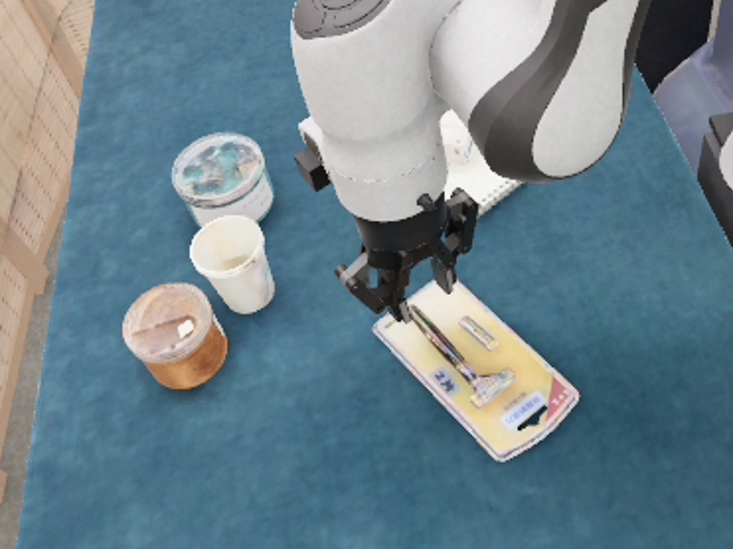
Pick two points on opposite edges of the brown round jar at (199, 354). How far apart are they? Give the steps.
True size ≈ 7.8 cm
Edge pixels: (158, 381), (227, 337)
Size in pixels = √((227 − 158)² + (381 − 337)²) = 82 px
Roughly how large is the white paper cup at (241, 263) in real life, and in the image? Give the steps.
True size ≈ 10.1 cm
Edge pixels: (207, 223), (270, 298)
Size in pixels = √((270 − 207)² + (298 − 223)²) = 98 px
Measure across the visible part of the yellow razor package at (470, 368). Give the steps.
True size ≈ 9.8 cm
Edge pixels: (439, 400), (510, 329)
Size in pixels = √((510 − 439)² + (400 − 329)²) = 100 px
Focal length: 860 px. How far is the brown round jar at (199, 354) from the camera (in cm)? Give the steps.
Distance = focal length × true size / size in pixels = 860 × 7.8 / 82 = 81.8 cm
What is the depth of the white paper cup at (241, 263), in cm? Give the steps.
Distance = focal length × true size / size in pixels = 860 × 10.1 / 98 = 88.6 cm
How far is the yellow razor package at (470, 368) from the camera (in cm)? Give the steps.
Distance = focal length × true size / size in pixels = 860 × 9.8 / 100 = 84.3 cm
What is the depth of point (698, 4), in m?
1.26
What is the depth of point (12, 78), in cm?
187.2
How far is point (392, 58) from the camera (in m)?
0.53
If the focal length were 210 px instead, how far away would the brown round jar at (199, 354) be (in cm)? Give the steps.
Distance = focal length × true size / size in pixels = 210 × 7.8 / 82 = 20.0 cm
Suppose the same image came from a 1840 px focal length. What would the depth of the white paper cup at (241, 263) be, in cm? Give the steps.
Distance = focal length × true size / size in pixels = 1840 × 10.1 / 98 = 189.6 cm
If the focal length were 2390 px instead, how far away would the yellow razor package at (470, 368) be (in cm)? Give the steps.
Distance = focal length × true size / size in pixels = 2390 × 9.8 / 100 = 234.2 cm
